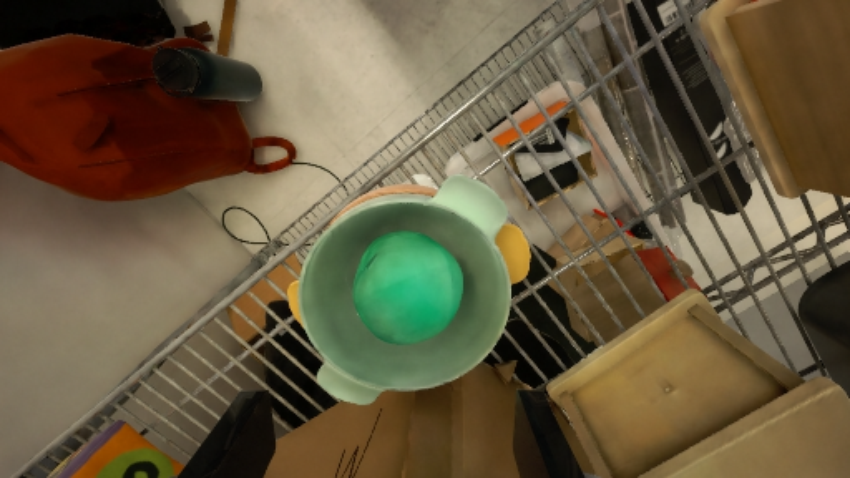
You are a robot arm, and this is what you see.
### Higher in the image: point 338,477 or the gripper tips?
The gripper tips

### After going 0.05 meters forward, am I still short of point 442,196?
Yes

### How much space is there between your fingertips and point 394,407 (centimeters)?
17.7 centimeters

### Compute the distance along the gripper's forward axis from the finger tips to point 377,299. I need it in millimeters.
80 millimeters

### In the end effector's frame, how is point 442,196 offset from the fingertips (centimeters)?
Right 1.8 centimeters, up 5.0 centimeters, forward 8.9 centimeters

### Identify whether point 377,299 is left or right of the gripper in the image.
Left

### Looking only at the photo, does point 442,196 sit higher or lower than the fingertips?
Higher

